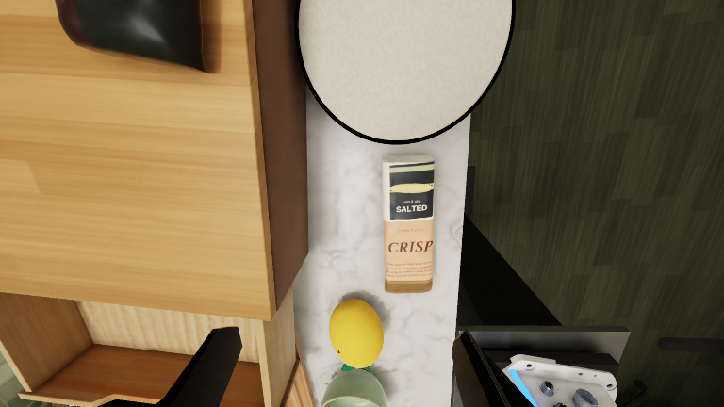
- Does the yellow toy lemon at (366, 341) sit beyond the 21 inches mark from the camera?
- no
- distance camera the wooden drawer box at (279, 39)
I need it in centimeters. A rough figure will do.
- roughly 20 centimeters
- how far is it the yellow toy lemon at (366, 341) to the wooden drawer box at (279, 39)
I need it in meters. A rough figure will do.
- roughly 0.36 meters
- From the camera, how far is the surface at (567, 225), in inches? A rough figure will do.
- roughly 49 inches
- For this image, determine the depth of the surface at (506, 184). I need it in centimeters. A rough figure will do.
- roughly 119 centimeters
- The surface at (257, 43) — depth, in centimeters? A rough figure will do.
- roughly 17 centimeters
